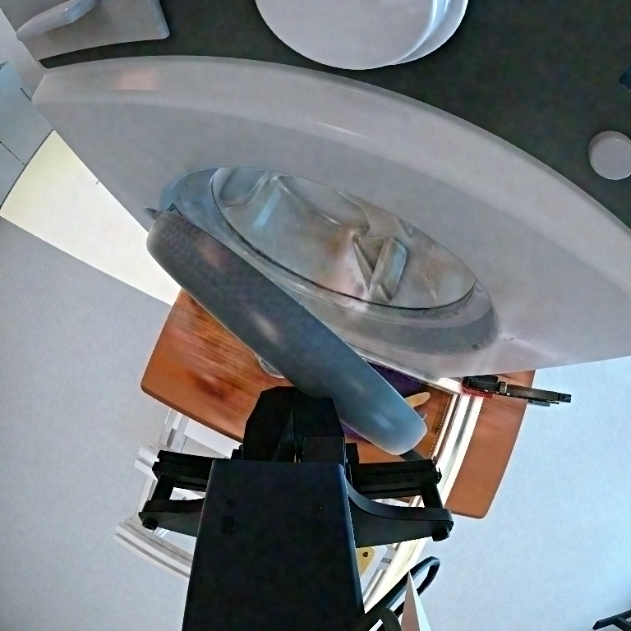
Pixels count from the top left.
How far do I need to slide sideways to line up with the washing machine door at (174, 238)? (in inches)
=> 2.2 inches left
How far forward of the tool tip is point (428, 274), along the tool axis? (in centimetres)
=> 20.2 centimetres
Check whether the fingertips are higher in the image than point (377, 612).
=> yep
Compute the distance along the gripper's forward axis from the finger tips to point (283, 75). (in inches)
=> 0.3 inches
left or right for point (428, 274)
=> right
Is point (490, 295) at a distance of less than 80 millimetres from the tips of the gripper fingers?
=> nope
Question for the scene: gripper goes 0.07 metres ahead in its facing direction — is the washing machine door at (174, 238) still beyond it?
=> nope
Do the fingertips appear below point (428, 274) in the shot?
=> yep
